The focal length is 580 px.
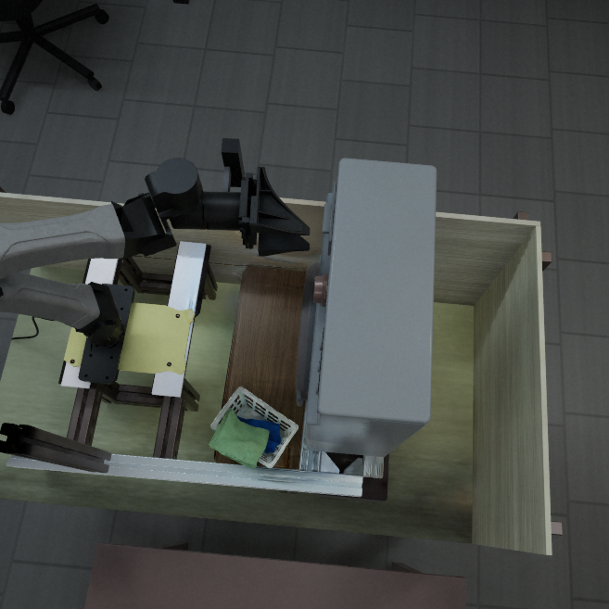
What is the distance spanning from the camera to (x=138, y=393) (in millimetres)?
1325

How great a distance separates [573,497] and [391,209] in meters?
1.602

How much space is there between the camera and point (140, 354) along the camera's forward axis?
3.759 ft

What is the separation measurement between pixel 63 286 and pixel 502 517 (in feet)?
2.849

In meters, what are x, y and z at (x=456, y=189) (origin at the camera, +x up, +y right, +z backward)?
(0.470, 0.622, -2.383)

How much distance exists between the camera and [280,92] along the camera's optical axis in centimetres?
255.3

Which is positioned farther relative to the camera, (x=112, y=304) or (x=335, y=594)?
(x=335, y=594)

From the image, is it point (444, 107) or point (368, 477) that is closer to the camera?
point (368, 477)

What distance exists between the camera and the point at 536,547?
0.886 meters

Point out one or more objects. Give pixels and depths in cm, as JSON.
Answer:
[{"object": "white basket", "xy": [246, 412], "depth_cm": 120.4}, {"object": "washing machine", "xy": [395, 308], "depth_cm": 77.4}, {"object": "green hand towel", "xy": [244, 439], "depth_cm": 112.9}]

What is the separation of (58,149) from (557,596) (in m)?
2.500

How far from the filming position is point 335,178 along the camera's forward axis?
2403mm

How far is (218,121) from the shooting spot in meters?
2.501

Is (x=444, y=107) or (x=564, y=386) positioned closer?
(x=564, y=386)

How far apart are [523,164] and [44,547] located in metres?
2.297

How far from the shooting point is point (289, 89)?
2558 millimetres

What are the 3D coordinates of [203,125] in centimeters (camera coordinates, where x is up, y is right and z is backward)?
(75.2, -42.4, -249.4)

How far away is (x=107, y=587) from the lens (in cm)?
121.1
